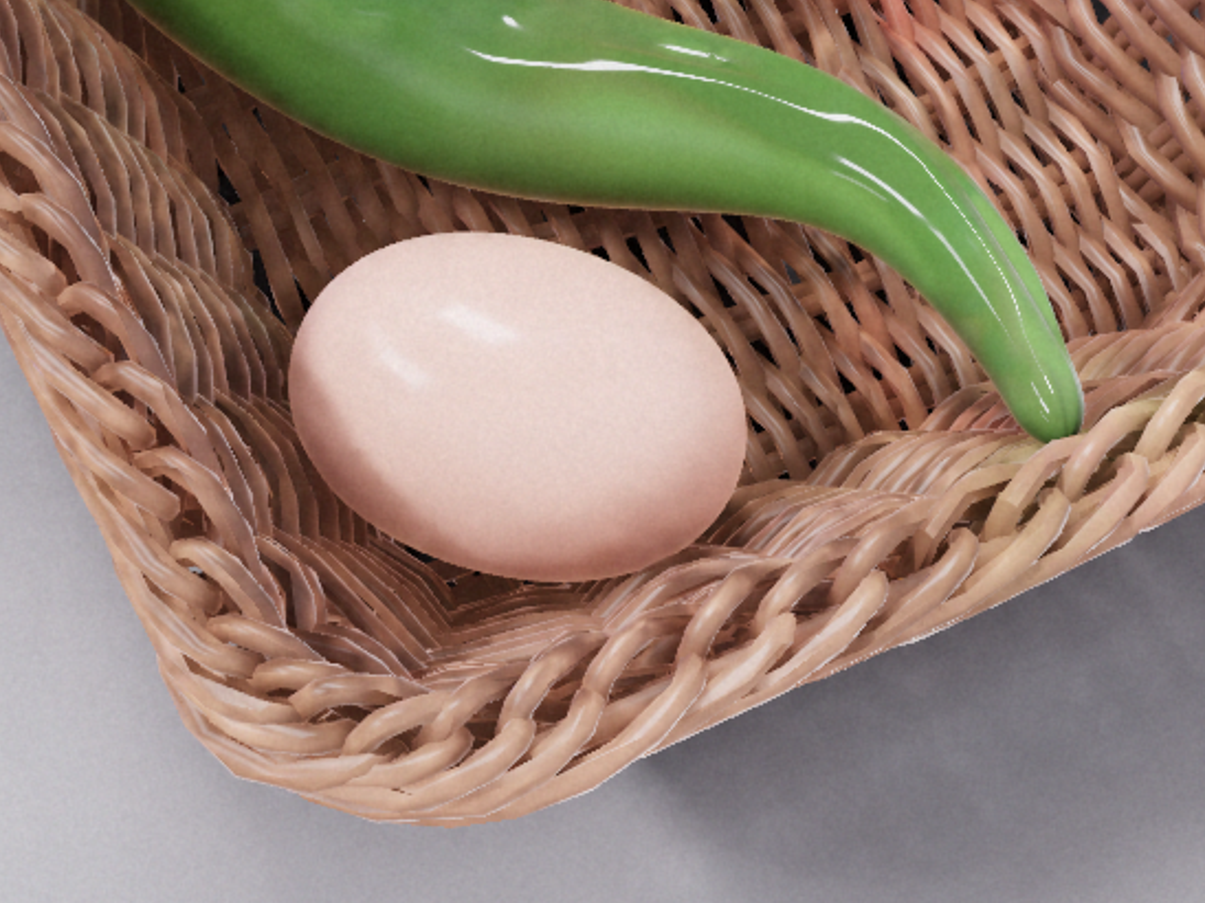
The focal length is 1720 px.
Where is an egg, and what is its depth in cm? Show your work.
Location: (513, 357)
Endpoints: (296, 334), (737, 481)
Apparent size = sqrt((737 - 296)^2 + (481 - 334)^2) = 465 px
Real size ≈ 5.6 cm
Distance from the camera = focal length * real size / apparent size = 1720 * 5.6 / 465 = 20.7 cm
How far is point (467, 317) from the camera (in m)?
0.20
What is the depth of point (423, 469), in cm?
20.1
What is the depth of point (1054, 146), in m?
0.26
